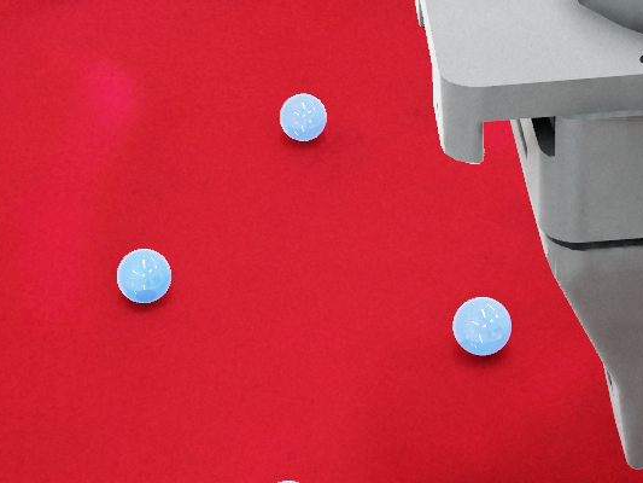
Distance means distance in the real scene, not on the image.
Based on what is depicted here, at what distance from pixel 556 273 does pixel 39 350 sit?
0.172 metres

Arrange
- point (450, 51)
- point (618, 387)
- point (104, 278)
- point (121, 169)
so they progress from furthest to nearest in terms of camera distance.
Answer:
1. point (121, 169)
2. point (104, 278)
3. point (618, 387)
4. point (450, 51)

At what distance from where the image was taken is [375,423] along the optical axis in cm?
34.2

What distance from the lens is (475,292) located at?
1.244ft

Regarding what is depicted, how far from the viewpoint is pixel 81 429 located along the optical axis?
348mm

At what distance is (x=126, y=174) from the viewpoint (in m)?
0.430

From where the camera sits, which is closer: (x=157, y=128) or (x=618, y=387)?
(x=618, y=387)

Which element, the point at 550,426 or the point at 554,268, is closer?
the point at 554,268

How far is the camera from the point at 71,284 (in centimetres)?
39.2

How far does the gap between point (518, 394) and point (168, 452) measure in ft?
0.262

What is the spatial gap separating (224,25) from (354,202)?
0.356ft

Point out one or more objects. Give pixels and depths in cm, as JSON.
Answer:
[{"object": "blue marble", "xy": [150, 283], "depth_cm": 37.8}]

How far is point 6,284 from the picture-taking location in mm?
394

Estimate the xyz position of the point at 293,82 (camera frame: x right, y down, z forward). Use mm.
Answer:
(-9, -49, 472)

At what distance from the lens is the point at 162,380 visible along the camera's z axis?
1.181ft

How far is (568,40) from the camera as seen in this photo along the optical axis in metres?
0.228

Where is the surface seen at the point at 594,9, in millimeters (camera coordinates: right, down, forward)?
(42, -36, 234)

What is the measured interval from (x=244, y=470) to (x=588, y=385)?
80mm
